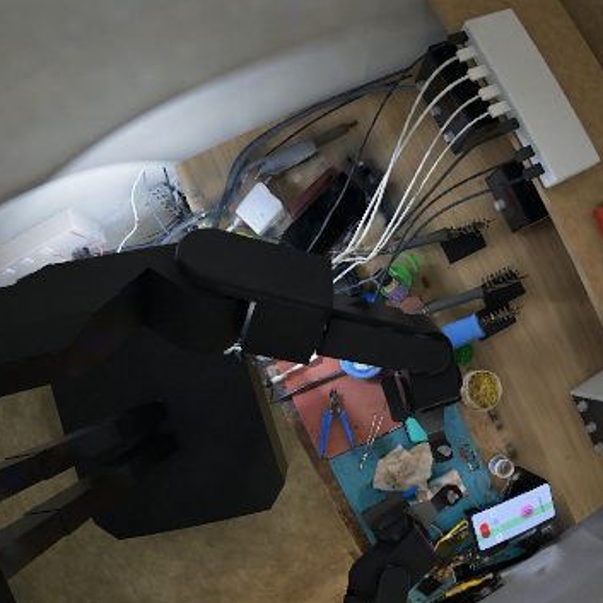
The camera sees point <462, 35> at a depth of 575 millimetres.
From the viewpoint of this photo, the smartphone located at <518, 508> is 778 millimetres away.
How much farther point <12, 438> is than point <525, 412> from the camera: 852 millimetres.
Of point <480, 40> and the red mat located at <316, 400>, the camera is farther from the red mat located at <316, 400>.
